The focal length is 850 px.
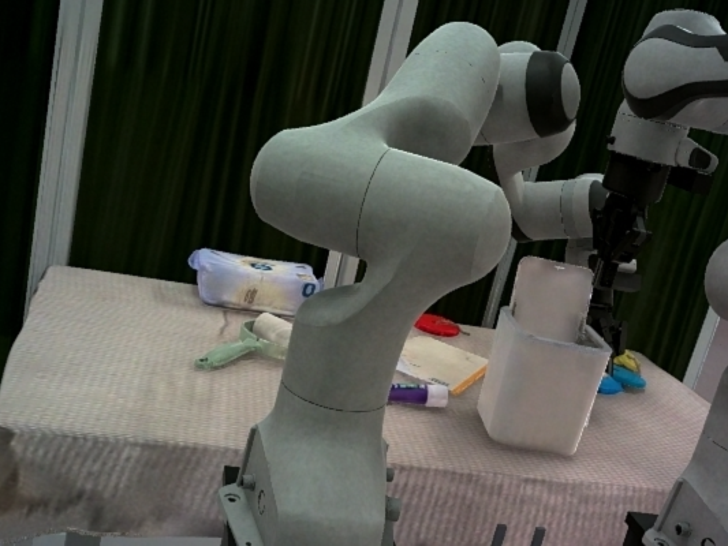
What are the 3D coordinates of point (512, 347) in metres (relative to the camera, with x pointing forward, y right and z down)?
(1.156, 0.203, 0.101)

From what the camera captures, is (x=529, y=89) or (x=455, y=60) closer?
(x=455, y=60)

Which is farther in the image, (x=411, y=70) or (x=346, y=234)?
(x=411, y=70)

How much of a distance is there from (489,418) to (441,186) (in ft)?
1.773

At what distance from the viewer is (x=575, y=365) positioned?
1.149 metres

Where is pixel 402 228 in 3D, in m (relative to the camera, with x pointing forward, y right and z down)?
(0.757, 0.034, -0.039)

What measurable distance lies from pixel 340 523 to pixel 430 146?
0.377 meters

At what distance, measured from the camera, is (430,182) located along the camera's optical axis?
2.490 feet

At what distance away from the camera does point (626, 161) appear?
103.5cm

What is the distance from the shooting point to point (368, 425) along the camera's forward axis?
0.828 metres

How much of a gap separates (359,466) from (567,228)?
69.7cm

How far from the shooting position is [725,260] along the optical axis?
0.883 meters

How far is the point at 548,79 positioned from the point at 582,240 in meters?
0.494

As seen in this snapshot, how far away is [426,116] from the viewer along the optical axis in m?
0.848

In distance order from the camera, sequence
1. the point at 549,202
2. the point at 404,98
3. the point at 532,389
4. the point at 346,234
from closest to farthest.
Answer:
the point at 346,234, the point at 404,98, the point at 532,389, the point at 549,202

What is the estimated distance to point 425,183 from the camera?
2.488 feet

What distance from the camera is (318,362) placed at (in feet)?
2.639

